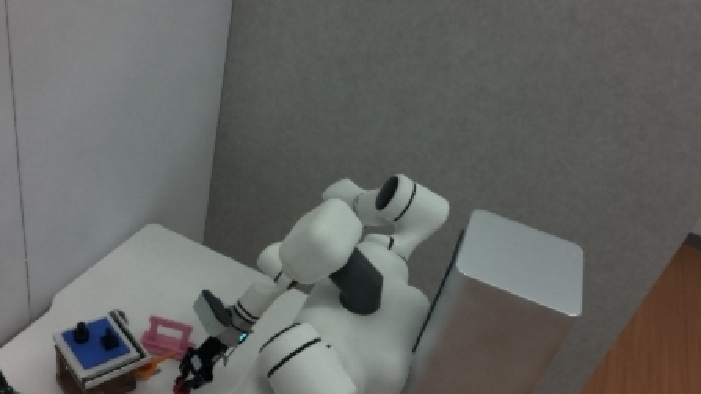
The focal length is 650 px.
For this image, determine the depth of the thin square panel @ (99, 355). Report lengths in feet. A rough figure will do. 4 feet.
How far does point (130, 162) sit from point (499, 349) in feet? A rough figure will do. 4 feet.
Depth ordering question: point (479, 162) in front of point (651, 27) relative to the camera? No.
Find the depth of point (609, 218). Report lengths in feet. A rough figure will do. 6 feet.
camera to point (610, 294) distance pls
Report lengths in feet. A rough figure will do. 6 feet.
